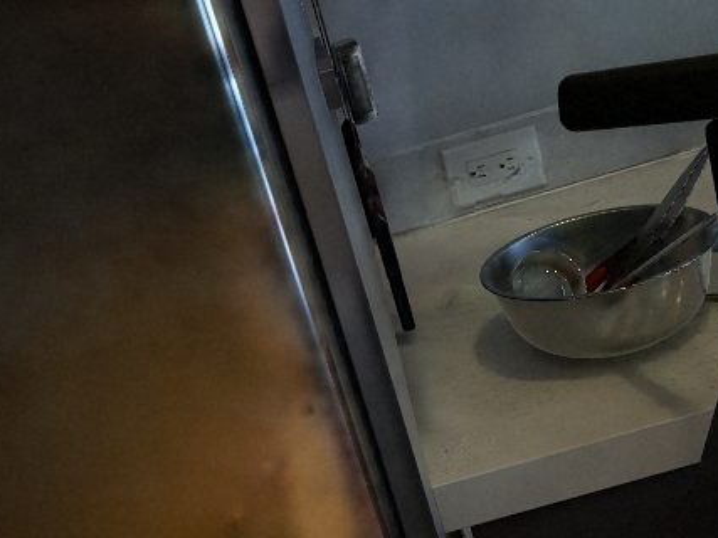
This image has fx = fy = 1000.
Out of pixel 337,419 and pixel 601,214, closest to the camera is pixel 337,419.
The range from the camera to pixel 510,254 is 90.3 centimeters.
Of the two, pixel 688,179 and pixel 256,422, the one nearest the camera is pixel 256,422.
